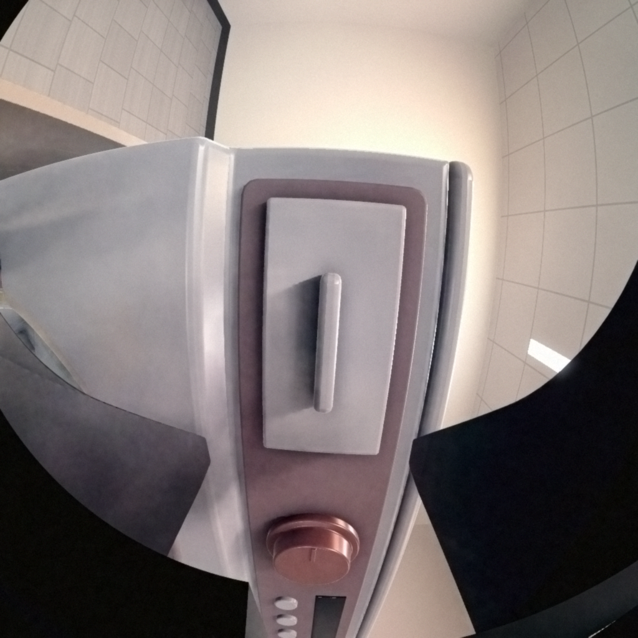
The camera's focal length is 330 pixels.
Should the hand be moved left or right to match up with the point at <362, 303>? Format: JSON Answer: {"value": "right"}
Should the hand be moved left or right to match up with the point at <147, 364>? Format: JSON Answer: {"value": "left"}
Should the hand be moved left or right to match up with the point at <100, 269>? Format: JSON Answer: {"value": "left"}
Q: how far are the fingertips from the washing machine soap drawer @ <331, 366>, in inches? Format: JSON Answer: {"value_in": 1.2}
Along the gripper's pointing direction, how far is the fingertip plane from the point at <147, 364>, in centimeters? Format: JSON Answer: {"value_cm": 1.6}
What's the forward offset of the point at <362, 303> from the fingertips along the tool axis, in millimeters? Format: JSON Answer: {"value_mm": 25}
